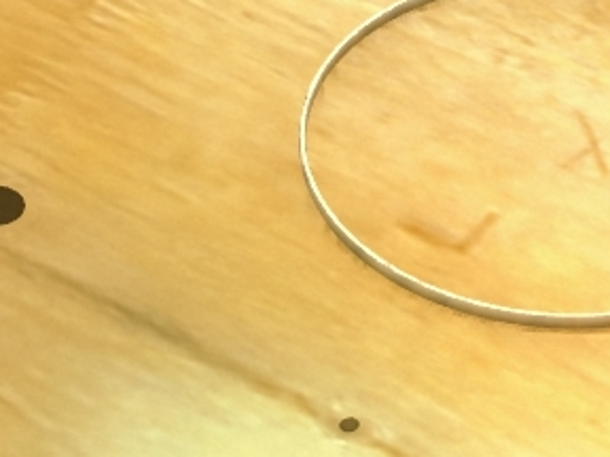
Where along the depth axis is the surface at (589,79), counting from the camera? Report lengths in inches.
24.8
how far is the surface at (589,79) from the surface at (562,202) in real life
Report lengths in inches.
1.1
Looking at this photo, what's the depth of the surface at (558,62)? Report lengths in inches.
25.0
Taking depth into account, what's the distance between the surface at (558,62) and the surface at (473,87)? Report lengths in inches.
0.6
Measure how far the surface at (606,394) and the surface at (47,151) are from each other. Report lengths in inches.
3.8
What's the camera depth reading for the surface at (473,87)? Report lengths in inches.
24.8
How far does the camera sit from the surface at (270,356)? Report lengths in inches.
23.1
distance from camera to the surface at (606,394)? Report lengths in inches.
22.9
